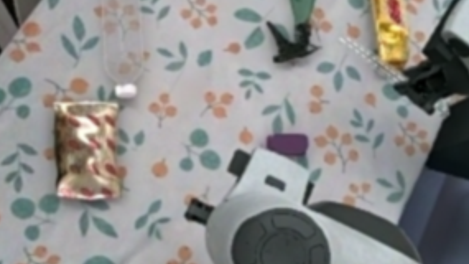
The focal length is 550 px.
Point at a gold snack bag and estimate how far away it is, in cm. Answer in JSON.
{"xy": [88, 165], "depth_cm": 81.8}
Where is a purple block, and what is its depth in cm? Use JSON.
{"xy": [293, 149], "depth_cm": 88.3}
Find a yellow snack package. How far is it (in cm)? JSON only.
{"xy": [384, 7], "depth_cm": 97.1}
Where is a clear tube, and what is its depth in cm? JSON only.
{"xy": [362, 53], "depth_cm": 81.4}
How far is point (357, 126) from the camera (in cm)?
95.9
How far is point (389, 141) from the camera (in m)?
0.963
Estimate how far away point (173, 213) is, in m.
0.861
